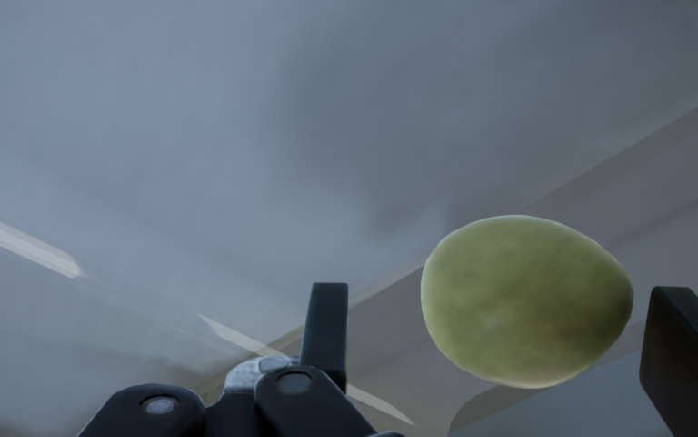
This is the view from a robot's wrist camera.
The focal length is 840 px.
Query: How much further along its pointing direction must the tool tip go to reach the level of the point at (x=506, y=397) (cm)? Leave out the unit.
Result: 32
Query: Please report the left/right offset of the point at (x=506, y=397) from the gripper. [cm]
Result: 7 right
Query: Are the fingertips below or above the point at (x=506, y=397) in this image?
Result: above
